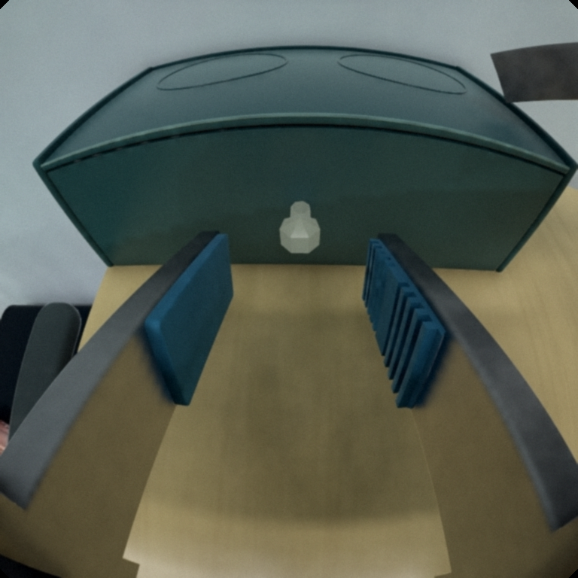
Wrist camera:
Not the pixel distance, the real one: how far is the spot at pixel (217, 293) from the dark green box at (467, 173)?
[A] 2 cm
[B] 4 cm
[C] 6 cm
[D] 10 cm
D
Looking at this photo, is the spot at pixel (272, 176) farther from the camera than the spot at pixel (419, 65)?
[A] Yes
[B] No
B
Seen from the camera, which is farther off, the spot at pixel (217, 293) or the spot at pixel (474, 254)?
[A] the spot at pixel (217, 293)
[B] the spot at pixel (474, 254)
B
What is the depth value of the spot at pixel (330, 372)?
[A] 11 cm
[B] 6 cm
A
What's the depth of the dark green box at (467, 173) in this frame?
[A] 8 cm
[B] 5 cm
A
